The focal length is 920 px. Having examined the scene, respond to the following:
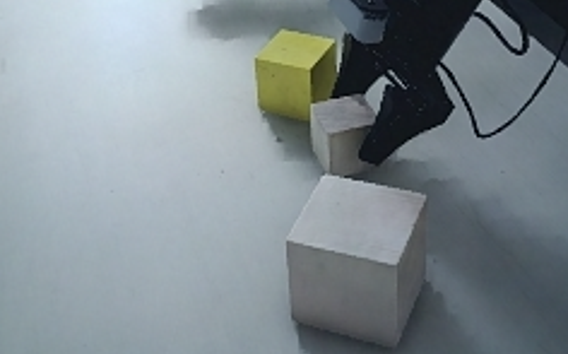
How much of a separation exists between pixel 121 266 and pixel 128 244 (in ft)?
0.083

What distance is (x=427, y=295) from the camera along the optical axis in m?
0.702

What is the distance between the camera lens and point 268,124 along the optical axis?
0.889m

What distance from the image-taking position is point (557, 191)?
0.787 metres

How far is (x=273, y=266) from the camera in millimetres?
735

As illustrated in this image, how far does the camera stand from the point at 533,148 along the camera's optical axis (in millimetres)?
836

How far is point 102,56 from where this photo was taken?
1008mm

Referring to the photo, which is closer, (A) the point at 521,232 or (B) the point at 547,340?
(B) the point at 547,340

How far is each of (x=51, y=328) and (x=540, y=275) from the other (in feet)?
1.218

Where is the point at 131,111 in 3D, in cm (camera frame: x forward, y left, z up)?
(91.8, 15.4, 6.6)

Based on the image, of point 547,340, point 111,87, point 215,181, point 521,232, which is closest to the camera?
point 547,340

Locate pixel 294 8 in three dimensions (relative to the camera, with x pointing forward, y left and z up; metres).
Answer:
(1.072, -0.013, 0.199)

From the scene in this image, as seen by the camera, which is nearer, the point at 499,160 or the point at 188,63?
the point at 499,160

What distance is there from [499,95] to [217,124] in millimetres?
280

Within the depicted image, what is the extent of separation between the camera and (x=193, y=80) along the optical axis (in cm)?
95.8

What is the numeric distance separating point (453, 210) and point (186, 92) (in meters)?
0.315

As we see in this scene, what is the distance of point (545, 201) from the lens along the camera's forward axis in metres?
0.778
